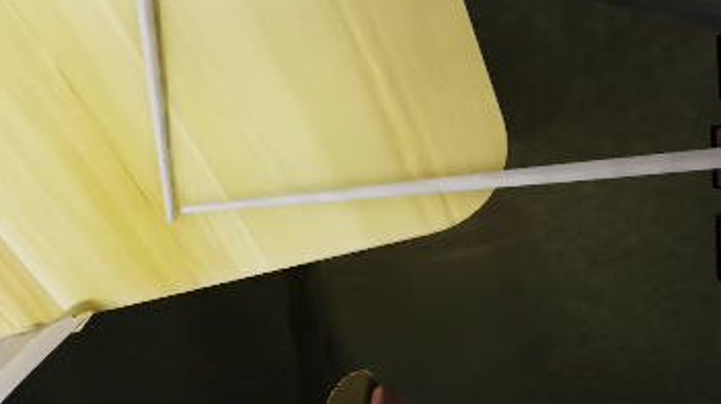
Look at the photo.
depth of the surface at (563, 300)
122 centimetres

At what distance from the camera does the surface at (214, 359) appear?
159 centimetres

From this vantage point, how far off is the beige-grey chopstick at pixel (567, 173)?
18 centimetres

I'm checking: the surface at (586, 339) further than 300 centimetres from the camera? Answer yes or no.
no

